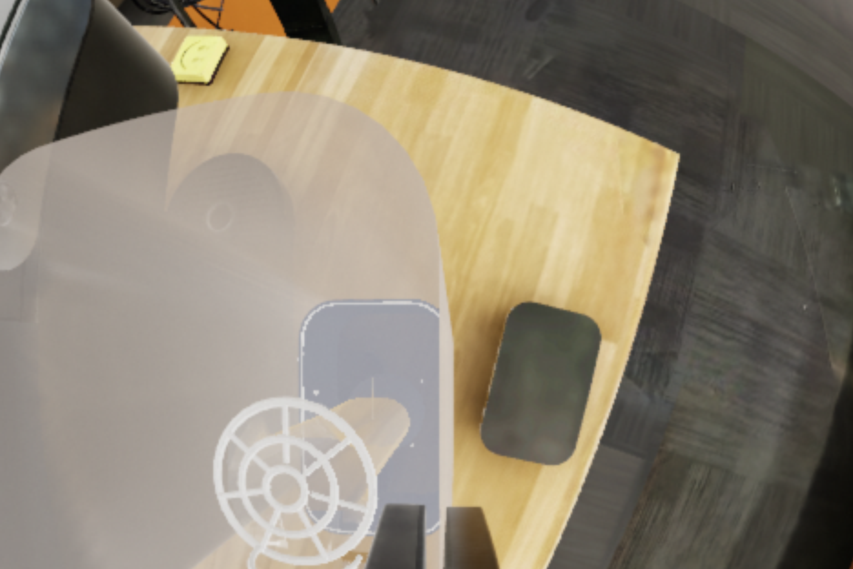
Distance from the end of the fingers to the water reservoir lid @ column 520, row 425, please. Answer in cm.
28.1 centimetres.
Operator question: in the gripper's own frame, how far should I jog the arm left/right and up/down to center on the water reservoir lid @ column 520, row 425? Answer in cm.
Right: 6.4 centimetres, down: 1.9 centimetres.
